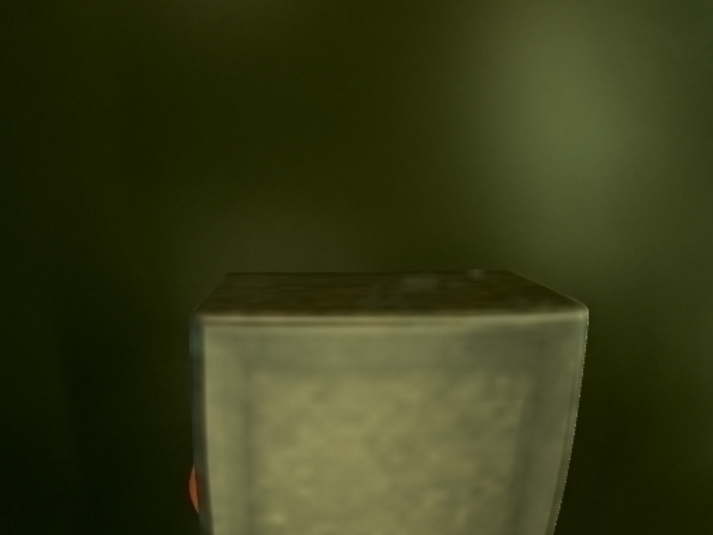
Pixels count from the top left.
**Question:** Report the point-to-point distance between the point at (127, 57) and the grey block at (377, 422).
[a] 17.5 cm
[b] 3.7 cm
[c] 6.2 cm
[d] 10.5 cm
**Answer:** [d] 10.5 cm

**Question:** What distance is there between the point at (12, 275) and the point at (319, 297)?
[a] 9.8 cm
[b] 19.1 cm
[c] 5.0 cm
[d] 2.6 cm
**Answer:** [a] 9.8 cm

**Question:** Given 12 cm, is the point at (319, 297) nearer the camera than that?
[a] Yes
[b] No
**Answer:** [a] Yes

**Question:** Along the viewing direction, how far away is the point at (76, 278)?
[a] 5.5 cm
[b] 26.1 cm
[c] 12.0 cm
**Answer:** [c] 12.0 cm

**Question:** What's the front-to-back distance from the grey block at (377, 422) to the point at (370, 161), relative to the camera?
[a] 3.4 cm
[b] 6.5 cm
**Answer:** [b] 6.5 cm

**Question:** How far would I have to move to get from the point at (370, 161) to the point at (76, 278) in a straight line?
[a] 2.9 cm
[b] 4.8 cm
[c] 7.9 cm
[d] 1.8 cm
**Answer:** [c] 7.9 cm

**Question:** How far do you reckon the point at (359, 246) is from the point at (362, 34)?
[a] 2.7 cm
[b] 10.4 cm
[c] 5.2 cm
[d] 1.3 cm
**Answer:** [c] 5.2 cm

